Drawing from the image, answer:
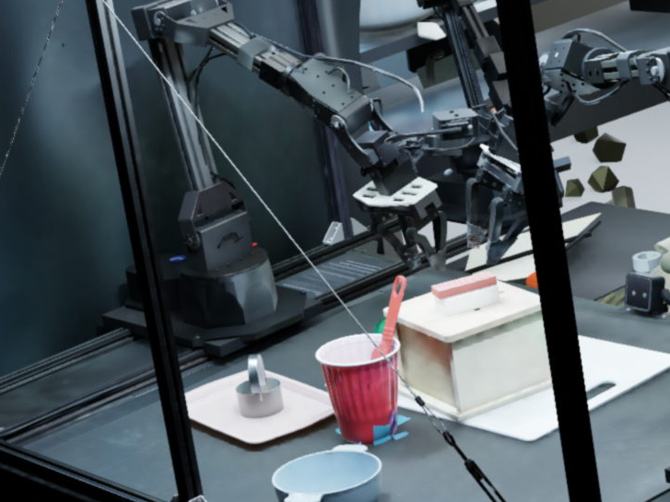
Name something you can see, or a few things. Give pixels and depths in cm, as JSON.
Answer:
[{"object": "metal cutter", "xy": [267, 393], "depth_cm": 262.8}, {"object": "white cutting board", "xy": [605, 369], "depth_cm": 260.9}, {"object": "red handled utensil", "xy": [384, 348], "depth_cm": 252.4}]

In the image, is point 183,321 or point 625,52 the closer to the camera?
point 625,52

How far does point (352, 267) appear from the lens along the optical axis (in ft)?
10.361

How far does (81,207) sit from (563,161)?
2.227ft

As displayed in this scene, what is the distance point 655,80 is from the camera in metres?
2.184

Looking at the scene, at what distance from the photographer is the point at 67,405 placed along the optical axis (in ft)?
8.974

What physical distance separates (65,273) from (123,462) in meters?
0.473

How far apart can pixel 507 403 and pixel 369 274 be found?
0.550 metres

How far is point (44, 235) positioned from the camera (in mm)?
2921

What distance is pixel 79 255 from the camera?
9.818ft

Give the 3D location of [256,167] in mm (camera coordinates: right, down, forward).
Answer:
(-115, -123, 3146)

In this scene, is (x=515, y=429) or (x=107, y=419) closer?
(x=515, y=429)

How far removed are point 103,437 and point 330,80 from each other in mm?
525

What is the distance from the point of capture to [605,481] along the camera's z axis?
231.9cm

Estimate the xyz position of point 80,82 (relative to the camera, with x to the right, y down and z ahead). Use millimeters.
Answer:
(-359, -238, 3028)

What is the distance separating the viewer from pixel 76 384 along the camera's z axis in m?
2.863

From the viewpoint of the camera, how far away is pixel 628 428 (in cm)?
244.4

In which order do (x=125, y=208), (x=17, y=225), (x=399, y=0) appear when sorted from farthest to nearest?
1. (x=399, y=0)
2. (x=17, y=225)
3. (x=125, y=208)
